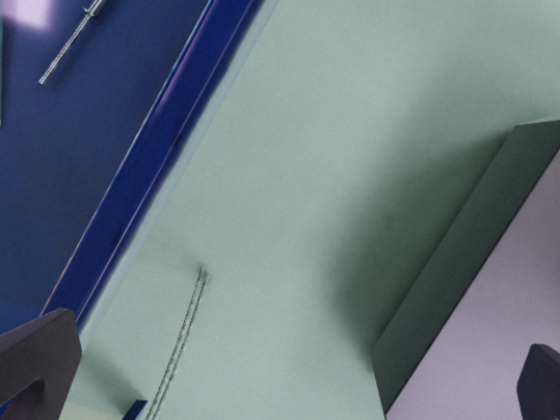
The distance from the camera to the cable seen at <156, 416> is 67 cm.
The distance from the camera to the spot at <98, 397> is 100 cm.
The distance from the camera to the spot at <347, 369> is 95 cm.
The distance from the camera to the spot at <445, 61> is 87 cm.
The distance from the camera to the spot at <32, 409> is 10 cm.
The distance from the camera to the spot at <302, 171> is 91 cm.
